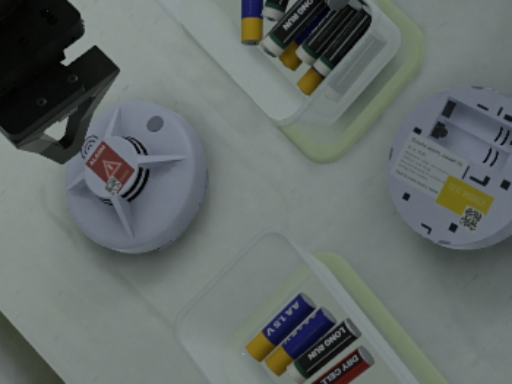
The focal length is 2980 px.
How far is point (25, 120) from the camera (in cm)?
150.9
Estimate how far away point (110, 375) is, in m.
1.90
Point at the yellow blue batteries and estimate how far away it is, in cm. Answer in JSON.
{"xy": [299, 336], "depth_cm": 181.6}
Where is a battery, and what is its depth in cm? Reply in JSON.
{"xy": [278, 46], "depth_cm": 186.0}
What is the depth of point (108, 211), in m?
1.90
